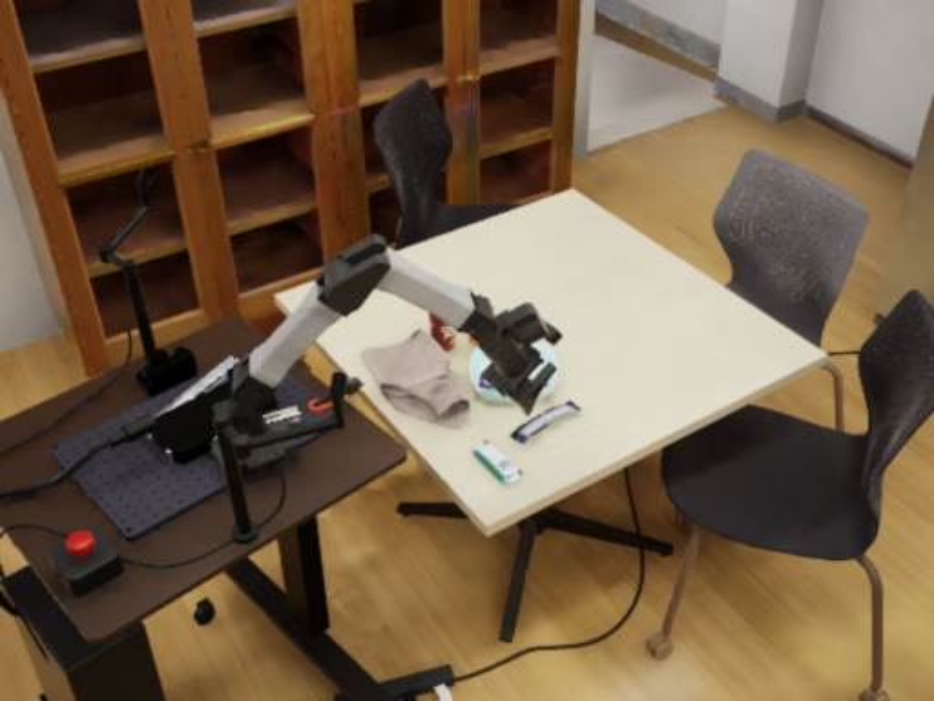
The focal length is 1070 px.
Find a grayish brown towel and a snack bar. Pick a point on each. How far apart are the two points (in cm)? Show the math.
Grayish brown towel: pixel (407, 384), depth ≈ 220.3 cm
Snack bar: pixel (520, 437), depth ≈ 212.0 cm
Gap across the image ≈ 25.1 cm
Depth gap = 220.3 − 212.0 = 8.3 cm
Straight-line distance = √(gap across the image² + depth gap²) = √(25.1² + 8.3²) = 26.4 cm
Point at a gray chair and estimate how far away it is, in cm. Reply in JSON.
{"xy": [812, 320], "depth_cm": 279.2}
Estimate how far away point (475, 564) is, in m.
2.786
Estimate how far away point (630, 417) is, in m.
2.179
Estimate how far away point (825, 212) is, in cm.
266.3
